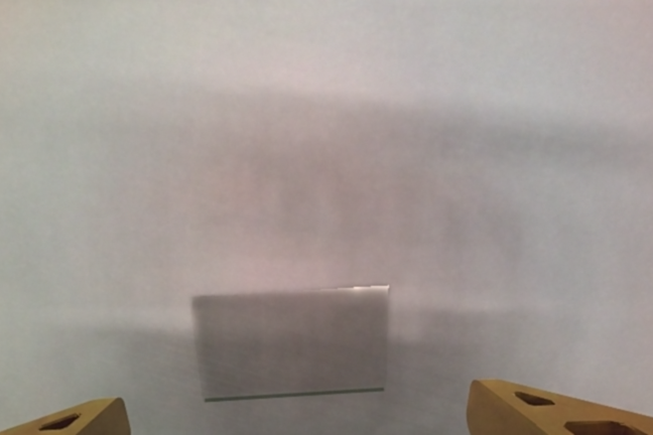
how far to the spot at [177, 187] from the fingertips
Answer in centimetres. Looks like 6.4 centimetres.
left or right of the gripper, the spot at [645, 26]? Right, judging by the image.
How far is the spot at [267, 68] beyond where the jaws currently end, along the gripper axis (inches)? 1.5 inches.
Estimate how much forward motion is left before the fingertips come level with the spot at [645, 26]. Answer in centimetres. Approximately 3.6 centimetres.
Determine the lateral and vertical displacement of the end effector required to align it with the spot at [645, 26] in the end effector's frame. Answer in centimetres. It's 9.0 centimetres to the right and 8.4 centimetres up in the gripper's frame.
